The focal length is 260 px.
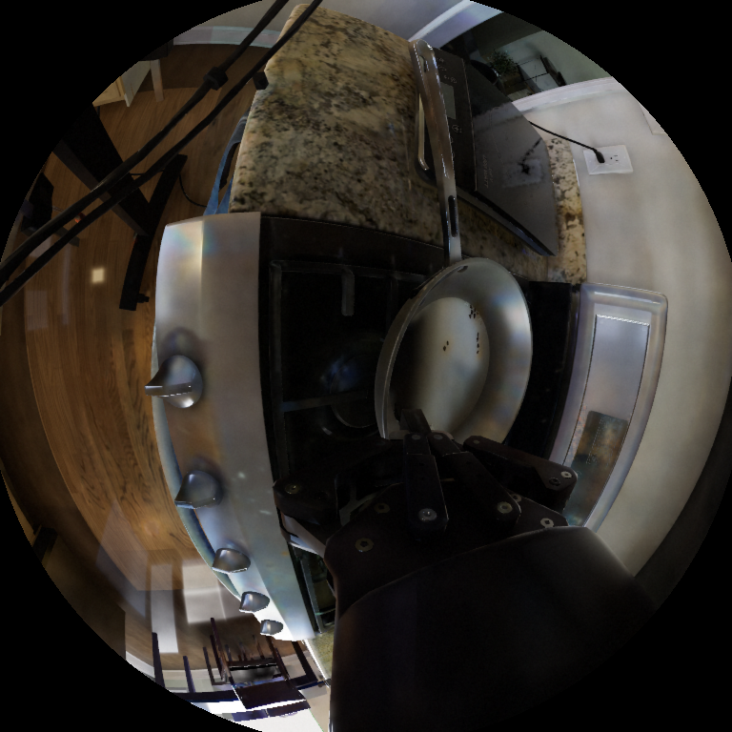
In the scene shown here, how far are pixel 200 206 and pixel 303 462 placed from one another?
1.09m

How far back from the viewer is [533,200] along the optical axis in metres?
0.31

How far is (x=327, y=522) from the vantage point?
0.07m

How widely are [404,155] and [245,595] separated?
2.151ft

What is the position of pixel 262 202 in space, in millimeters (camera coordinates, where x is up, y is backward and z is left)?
(147, -192, 93)

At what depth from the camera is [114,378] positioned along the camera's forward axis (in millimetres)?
741

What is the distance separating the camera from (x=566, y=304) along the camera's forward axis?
0.37 m

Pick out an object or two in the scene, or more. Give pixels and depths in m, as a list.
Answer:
- stove grate [347, 295]: 0.230 m
- silver frying pan [457, 343]: 0.311 m
- stove knob [183, 387]: 0.172 m

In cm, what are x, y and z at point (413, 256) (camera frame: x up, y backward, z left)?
(12.4, -27.7, -5.4)

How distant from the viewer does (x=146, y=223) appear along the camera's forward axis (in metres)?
0.58

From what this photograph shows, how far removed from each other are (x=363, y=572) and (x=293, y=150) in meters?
0.30

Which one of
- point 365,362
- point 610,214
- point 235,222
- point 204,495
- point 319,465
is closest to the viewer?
point 319,465

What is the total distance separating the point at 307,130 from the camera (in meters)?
0.19

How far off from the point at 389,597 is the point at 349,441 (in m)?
0.29

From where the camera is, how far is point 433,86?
0.12m

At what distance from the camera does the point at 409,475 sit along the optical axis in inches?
3.34

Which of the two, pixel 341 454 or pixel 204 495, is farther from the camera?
pixel 204 495

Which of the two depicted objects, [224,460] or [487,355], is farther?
[487,355]
